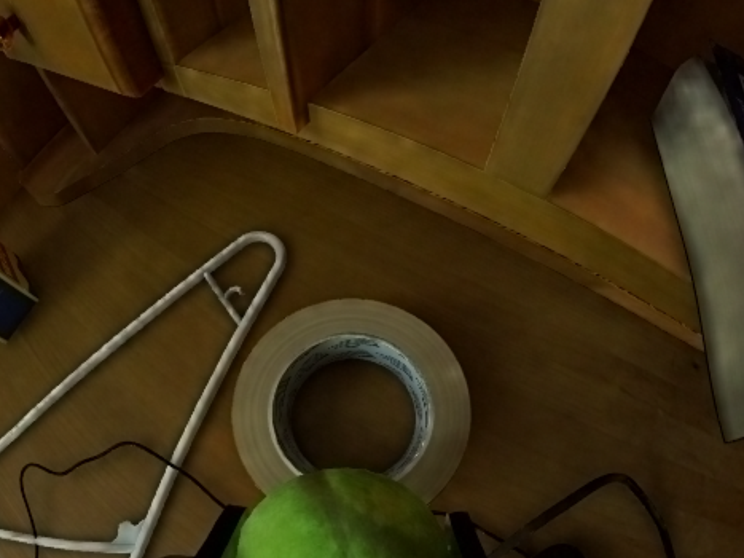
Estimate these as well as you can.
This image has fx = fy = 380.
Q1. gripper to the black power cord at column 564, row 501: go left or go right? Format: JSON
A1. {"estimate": "right"}

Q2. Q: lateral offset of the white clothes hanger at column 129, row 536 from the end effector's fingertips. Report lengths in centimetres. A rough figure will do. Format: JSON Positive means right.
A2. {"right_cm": -14}

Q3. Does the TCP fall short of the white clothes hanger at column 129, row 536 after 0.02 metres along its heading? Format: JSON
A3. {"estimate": true}

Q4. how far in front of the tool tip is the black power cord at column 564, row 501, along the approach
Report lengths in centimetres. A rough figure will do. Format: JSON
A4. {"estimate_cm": 5}

